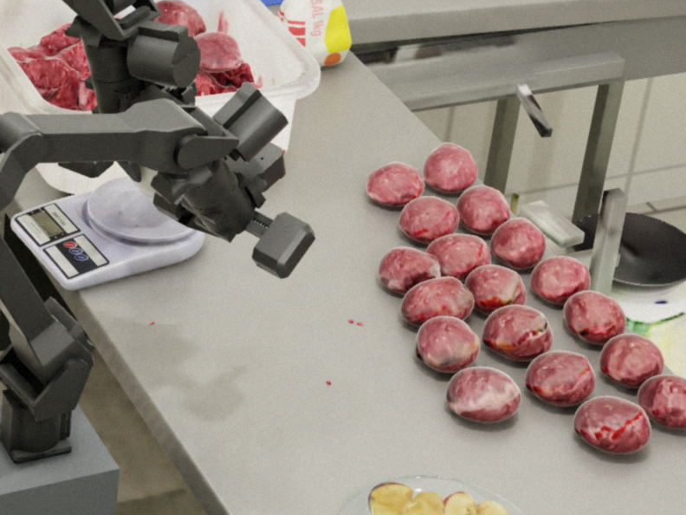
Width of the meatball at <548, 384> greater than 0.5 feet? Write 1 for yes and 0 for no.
0
